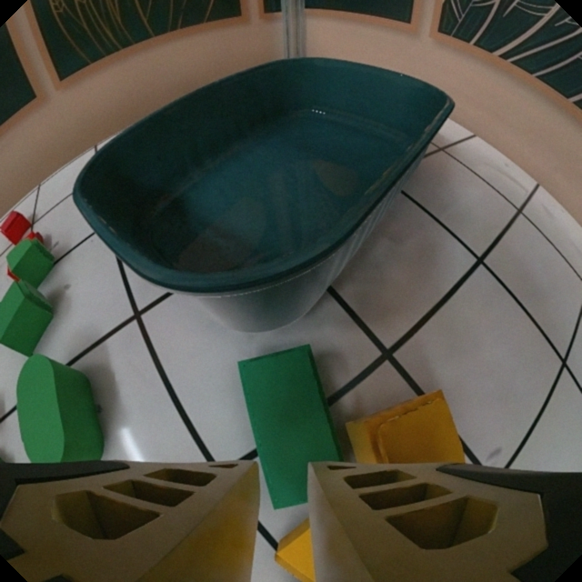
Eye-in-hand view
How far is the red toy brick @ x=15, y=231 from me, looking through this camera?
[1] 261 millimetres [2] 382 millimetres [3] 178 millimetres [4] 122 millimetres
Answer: 3
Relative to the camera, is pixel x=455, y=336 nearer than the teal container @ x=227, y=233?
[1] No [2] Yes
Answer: 2
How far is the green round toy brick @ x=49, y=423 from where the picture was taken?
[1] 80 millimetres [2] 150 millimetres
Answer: 1
